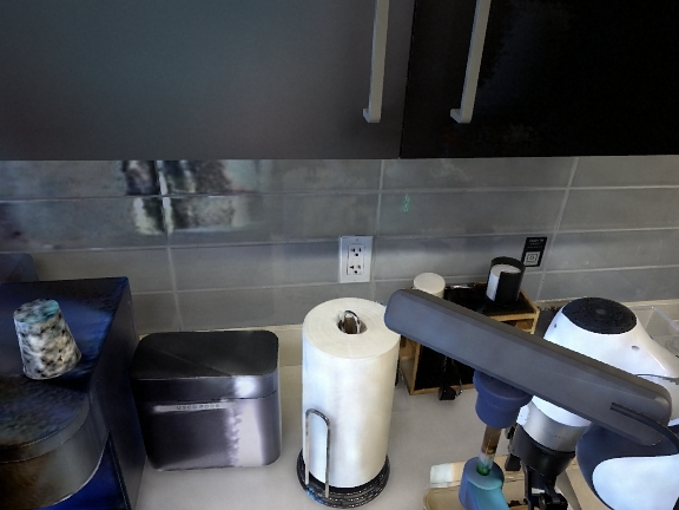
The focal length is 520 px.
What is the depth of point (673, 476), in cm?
42.4
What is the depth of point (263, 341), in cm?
89.3
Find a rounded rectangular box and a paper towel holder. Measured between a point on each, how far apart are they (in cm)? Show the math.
Rounded rectangular box: at (229, 420), depth ~ 86.3 cm
Paper towel holder: at (353, 491), depth ~ 86.4 cm
Gap across the image ~ 23.9 cm
Depth gap = 86.4 - 86.3 = 0.1 cm
Distance = sqrt(gap across the image**2 + depth gap**2) = sqrt(23.9**2 + 0.1**2) = 23.9 cm
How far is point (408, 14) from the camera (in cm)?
52.5
